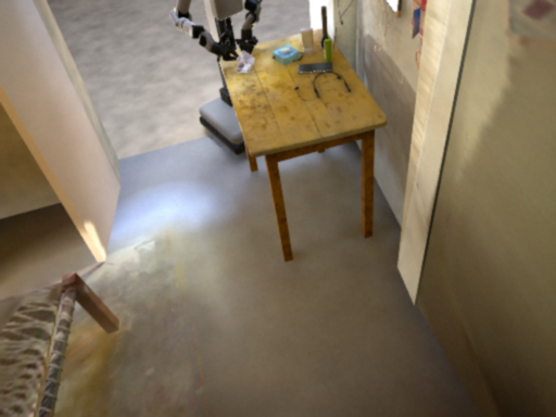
Prompt: Point <67, 57> closer than point <147, 144>?
Response: yes

Prompt: how much further is point <177, 131> than point <321, 47> from the cam
Report lengths in feet.
Response: 3.2 ft

Prompt: Not the pixel distance, the real one: how far is the black phone at <303, 70> from point <225, 0> in feet?
Response: 2.3 ft

Prompt: I want to know how far the black phone at <303, 70> is from the camera. Report lengths in feet.
Response: 7.8 ft

